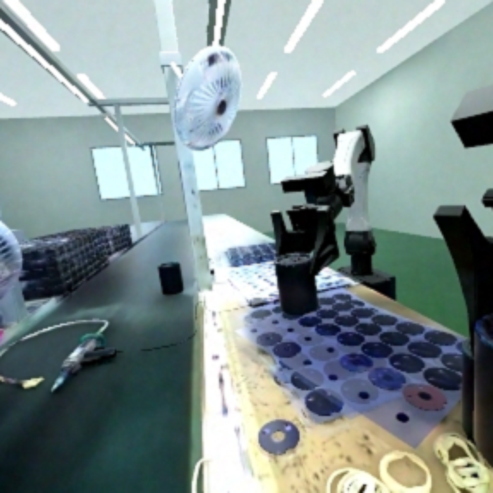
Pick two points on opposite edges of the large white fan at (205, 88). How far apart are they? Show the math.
Actual size ~ 16.7 cm
Endpoints: (197, 53), (218, 141)
Apparent size = sqrt((218 - 197)**2 + (141 - 53)**2) = 90 px
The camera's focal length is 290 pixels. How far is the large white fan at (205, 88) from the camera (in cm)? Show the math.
Depth = focal length * actual size / apparent size = 290 * 16.7 / 90 = 53.8 cm
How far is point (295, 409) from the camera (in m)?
0.375
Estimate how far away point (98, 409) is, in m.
0.450
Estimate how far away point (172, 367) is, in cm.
54.7
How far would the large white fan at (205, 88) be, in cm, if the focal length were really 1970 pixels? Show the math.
Depth = focal length * actual size / apparent size = 1970 * 16.7 / 90 = 365.5 cm
